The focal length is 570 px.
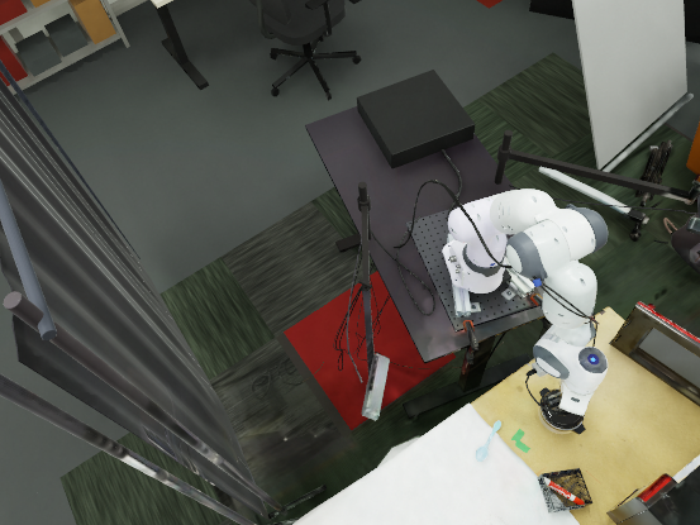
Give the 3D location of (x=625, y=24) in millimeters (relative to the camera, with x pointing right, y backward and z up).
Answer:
(1264, -2777, 1099)

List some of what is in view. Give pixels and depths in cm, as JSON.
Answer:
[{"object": "black mesh basket", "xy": [562, 509], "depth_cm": 169.2}]

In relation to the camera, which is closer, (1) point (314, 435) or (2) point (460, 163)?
(2) point (460, 163)

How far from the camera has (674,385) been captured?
6.088 feet

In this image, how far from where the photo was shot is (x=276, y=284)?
3.041 metres

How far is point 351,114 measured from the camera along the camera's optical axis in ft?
8.043

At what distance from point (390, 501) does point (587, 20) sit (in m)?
2.184

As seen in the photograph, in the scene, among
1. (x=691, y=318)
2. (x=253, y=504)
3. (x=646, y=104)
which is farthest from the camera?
(x=646, y=104)

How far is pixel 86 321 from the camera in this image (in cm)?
119.5

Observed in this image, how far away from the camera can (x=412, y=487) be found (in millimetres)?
1785

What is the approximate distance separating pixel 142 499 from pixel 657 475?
80.31 inches

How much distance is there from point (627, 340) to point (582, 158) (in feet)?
5.513

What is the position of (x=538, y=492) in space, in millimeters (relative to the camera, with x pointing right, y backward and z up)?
(554, -1752, -683)

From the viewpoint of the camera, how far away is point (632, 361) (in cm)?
193.8

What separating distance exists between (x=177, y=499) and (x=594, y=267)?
2.265 meters

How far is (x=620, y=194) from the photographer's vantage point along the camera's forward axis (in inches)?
123.65

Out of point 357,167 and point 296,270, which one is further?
point 296,270

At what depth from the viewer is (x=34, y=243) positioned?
3.624 ft
